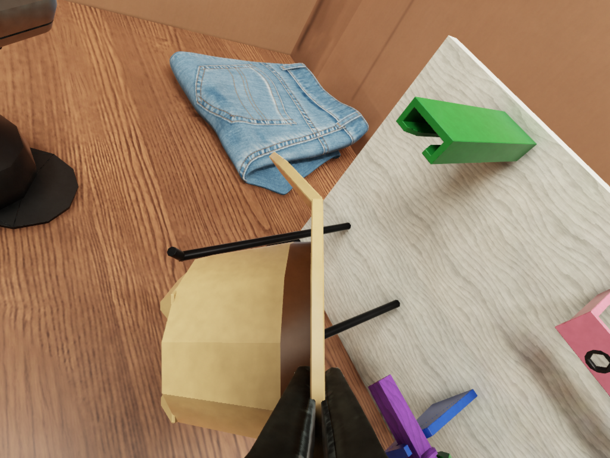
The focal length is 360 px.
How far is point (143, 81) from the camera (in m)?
0.525
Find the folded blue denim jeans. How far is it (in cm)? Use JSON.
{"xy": [268, 113], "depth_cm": 54.9}
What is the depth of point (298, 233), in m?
0.334
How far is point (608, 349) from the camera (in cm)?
17.7
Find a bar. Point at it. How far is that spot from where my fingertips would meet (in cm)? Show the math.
Where the fingertips would meet: at (317, 392), depth: about 9.2 cm
Bar: at (411, 430), depth: about 24.9 cm
Ahead = object depth - fingertip depth = 24.9 - 9.2 = 15.7 cm
Right of the fingertips: about 7.0 cm
Down from the fingertips: about 9.7 cm
Distance = sqrt(ahead^2 + right^2 + down^2) = sqrt(15.7^2 + 7.0^2 + 9.7^2) = 19.7 cm
